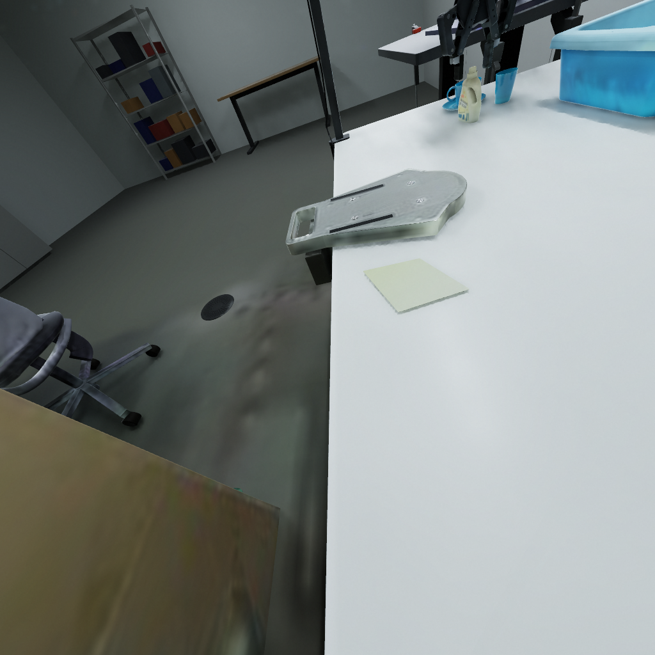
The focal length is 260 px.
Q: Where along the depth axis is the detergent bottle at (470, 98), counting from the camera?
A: 55.7 centimetres
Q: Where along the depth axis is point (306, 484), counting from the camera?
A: 80.7 centimetres
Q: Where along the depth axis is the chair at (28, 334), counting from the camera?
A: 100.7 centimetres
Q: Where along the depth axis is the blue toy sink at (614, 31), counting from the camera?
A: 39.5 centimetres
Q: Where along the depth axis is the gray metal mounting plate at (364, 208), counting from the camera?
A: 41.4 centimetres
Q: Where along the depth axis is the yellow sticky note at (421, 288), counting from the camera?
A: 29.2 centimetres
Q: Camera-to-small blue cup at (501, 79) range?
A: 58.0 centimetres
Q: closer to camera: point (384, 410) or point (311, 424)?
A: point (384, 410)
